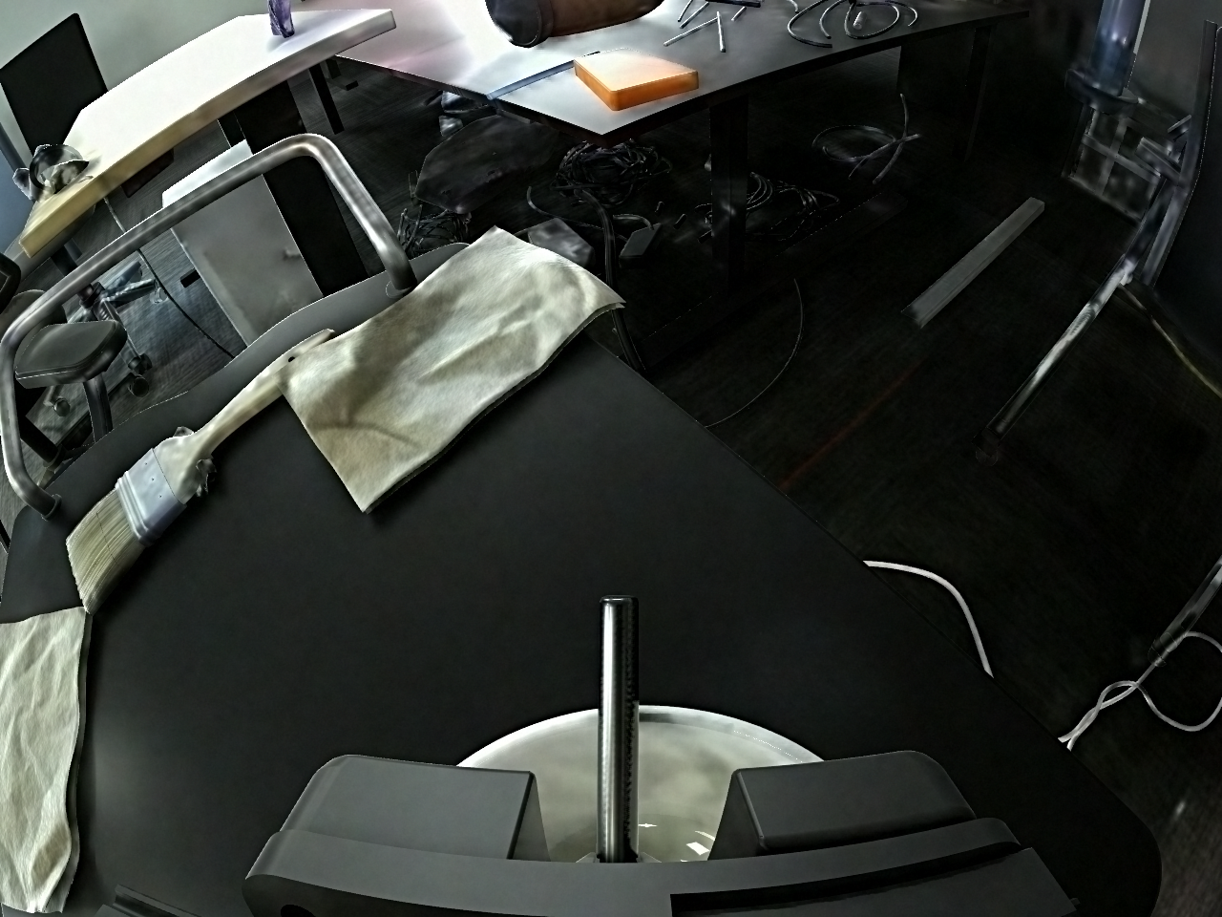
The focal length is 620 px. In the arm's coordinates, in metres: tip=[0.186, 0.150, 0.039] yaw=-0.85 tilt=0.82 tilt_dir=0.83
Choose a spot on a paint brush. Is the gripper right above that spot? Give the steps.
Paint brush: at (125, 534)
Spot straight below the gripper: (626, 859)
Gap right in the image ≈ -0.258 m
Gap up in the image ≈ 0.119 m
Image right, in the arm's axes = (cos(yaw), sin(yaw)) = (cos(-0.85), sin(-0.85)) = (0.660, -0.751)
Image up, in the arm's axes = (-sin(yaw), cos(yaw)) = (0.751, 0.660)
Move = gap right × image right + gap up × image up = -0.258 × (0.660, -0.751) + 0.119 × (0.751, 0.660) = (-0.081, 0.272) m
Goal = tip + move = (0.186, 0.150) + (-0.081, 0.272) = (0.105, 0.422) m
Length of the move = √((-0.081)² + 0.272²) = 0.284 m
Lined up (within 0.02 m)? 0.284 ≥ 0.02, so no
